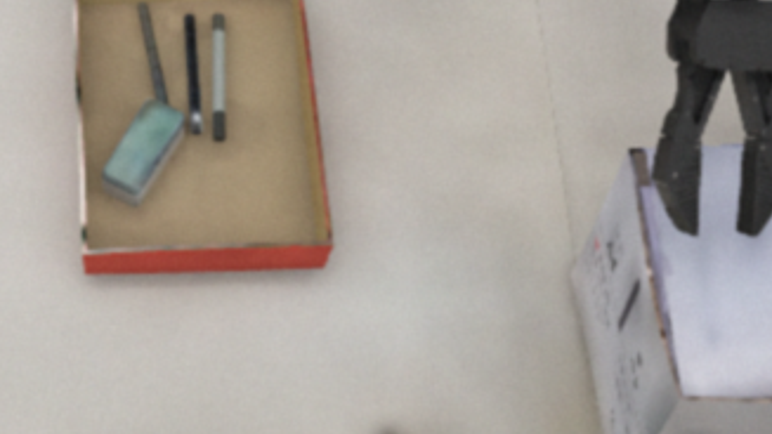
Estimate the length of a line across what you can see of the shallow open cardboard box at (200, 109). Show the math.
Real size ≈ 23.2 cm
Endpoints: (78, 115), (315, 105)
Apparent size = √((315 − 78)² + (115 − 105)²) = 237 px
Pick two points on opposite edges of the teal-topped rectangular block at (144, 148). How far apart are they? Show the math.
Real size ≈ 10.3 cm
Endpoints: (115, 198), (170, 106)
Apparent size = √((170 − 115)² + (198 − 106)²) = 107 px
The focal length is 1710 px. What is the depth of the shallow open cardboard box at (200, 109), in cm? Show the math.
Depth = focal length × real size / apparent size = 1710 × 23.2 / 237 = 167.4 cm
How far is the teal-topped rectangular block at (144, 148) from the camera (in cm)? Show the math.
Depth = focal length × real size / apparent size = 1710 × 10.3 / 107 = 164.6 cm
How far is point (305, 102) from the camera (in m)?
1.659
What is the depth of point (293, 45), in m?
1.728
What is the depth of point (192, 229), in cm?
160.0
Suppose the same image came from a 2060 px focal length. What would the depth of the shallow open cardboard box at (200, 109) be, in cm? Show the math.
Depth = focal length × real size / apparent size = 2060 × 23.2 / 237 = 201.7 cm
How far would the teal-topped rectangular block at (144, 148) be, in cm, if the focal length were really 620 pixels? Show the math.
Depth = focal length × real size / apparent size = 620 × 10.3 / 107 = 59.7 cm
